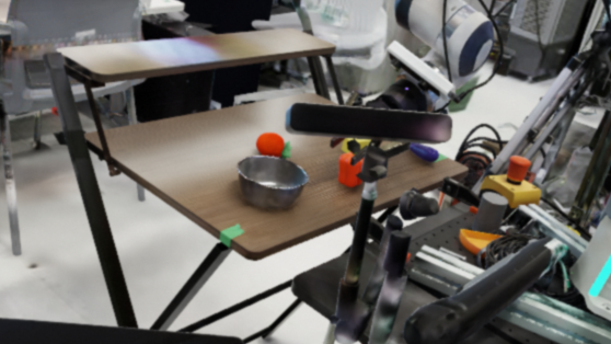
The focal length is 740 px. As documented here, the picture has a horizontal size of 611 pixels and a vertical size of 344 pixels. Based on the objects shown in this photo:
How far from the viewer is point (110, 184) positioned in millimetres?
2642

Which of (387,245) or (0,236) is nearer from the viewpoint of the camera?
(387,245)

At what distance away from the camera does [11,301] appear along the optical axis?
6.439 feet

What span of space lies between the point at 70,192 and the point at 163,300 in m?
0.675

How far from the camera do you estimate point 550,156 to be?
2292mm

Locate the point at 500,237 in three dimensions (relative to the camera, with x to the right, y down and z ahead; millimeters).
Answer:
(302, 101, 1143)

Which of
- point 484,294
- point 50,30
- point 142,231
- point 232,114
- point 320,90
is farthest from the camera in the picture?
point 142,231

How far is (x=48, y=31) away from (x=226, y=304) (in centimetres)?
89.8

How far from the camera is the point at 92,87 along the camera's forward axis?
4.085 ft

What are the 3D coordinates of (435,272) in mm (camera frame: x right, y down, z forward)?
(181, 140, 1030)

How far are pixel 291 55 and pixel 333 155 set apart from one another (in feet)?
0.861

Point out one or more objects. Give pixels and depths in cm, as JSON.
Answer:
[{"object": "purple eggplant", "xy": [421, 150], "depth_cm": 149.2}, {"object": "gray cylinder", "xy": [486, 224], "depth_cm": 120.4}, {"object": "red tomato", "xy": [265, 140], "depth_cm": 135.3}, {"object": "silver bowl", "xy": [273, 183], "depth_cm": 126.6}]

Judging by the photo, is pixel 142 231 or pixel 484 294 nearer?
pixel 484 294

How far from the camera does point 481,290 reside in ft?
3.119

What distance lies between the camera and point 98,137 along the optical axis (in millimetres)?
1309

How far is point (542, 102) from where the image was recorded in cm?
210.1

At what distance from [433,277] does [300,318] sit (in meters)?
1.145

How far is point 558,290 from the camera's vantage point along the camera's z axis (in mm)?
1106
